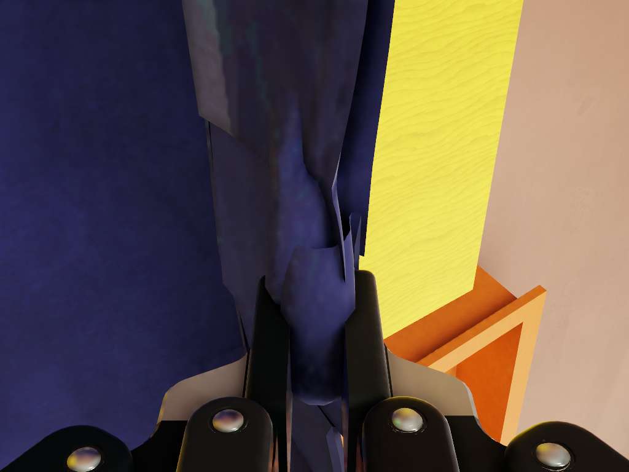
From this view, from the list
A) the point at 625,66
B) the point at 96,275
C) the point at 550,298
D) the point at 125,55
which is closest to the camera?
the point at 125,55

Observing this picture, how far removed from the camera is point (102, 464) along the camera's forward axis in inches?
3.78

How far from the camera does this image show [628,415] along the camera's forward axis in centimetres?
122.2

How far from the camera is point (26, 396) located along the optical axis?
0.319m

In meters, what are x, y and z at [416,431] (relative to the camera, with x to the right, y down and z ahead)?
(0.014, 0.026, 0.100)

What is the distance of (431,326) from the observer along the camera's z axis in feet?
1.933

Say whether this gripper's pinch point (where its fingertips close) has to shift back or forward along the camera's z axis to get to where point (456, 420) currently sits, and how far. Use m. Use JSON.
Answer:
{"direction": "back", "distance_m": 0.037}

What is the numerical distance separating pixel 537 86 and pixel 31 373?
40.2 centimetres

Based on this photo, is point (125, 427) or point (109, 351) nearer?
point (109, 351)

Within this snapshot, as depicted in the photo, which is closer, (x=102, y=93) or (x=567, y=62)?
(x=102, y=93)

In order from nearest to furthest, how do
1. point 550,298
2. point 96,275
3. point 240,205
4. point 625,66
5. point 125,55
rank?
point 240,205
point 125,55
point 96,275
point 625,66
point 550,298

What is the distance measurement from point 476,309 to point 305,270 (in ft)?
1.619

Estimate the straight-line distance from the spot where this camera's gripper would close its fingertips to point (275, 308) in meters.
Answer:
0.018

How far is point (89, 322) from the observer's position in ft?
1.031

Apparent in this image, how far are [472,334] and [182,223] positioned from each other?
316mm

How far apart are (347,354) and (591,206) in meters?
0.648

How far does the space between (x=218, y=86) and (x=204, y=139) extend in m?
0.130

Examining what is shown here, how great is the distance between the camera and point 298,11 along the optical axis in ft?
0.428

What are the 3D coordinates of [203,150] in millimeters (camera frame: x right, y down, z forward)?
(-44, -34, 295)

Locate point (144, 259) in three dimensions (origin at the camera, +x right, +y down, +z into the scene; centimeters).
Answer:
(-7.0, 1.0, 31.1)

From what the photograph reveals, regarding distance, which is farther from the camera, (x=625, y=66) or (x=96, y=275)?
(x=625, y=66)

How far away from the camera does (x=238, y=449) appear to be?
97 millimetres

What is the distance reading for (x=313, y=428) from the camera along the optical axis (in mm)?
206

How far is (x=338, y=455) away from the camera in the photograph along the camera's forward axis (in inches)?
7.79

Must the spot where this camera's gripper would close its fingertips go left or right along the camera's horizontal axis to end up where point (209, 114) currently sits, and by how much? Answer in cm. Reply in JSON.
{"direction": "left", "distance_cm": 2.5}

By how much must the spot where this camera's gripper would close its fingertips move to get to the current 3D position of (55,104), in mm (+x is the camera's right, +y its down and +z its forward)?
(-86, -58, 103)
